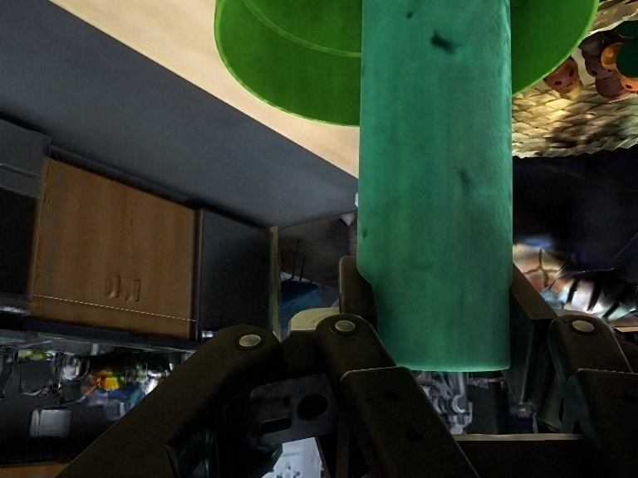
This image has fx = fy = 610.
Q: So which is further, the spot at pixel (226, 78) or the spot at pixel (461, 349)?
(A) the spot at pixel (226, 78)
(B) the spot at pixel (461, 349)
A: A
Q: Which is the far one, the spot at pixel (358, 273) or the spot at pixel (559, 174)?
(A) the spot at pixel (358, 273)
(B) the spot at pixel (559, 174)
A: B
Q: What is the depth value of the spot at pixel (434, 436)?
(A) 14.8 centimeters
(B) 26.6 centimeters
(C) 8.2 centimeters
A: C
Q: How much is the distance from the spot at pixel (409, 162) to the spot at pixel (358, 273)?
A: 3.0 centimeters.
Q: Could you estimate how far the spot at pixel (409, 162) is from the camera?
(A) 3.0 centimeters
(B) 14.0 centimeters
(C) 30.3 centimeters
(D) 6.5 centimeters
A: B
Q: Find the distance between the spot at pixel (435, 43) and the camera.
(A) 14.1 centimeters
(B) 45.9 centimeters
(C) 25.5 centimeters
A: A
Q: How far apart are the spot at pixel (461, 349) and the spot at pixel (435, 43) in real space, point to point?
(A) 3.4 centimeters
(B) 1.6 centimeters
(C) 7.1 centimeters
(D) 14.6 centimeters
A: C
